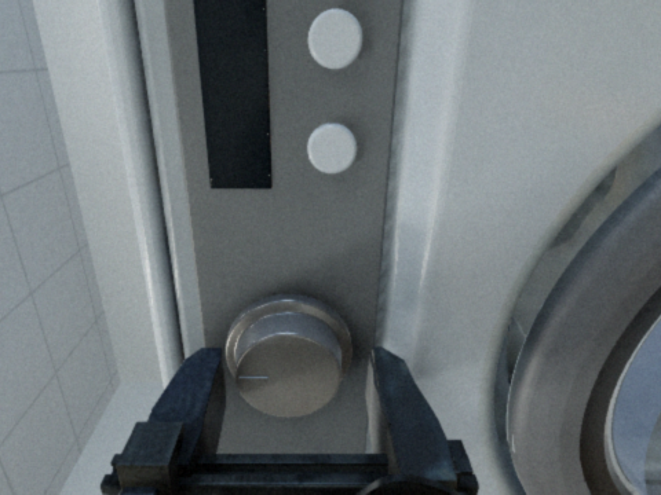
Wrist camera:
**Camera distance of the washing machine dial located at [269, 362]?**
~15 centimeters

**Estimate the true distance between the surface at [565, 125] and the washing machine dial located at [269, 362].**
~12 centimeters

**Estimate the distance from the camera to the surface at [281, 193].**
~14 centimeters

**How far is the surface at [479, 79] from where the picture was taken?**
~12 centimeters

